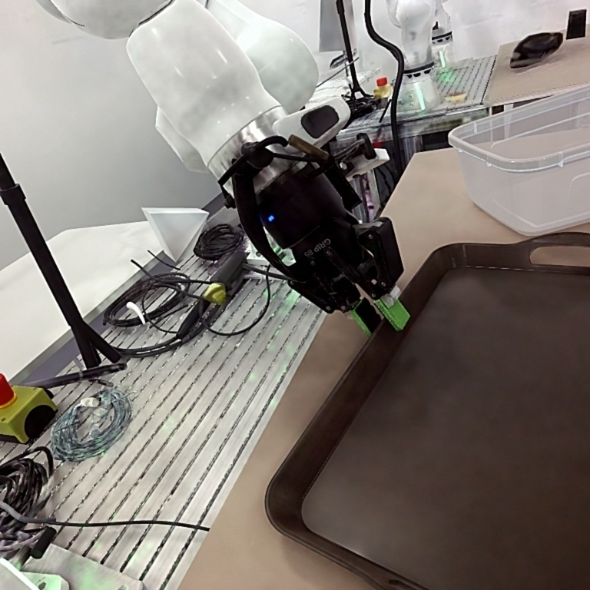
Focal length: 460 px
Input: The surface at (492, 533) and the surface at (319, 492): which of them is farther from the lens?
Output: surface at (319, 492)
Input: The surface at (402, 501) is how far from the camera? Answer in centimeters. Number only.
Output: 32.3
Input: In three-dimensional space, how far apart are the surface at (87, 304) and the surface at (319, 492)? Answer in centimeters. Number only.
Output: 82.3
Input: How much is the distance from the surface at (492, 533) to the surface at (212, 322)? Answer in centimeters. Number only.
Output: 67.0
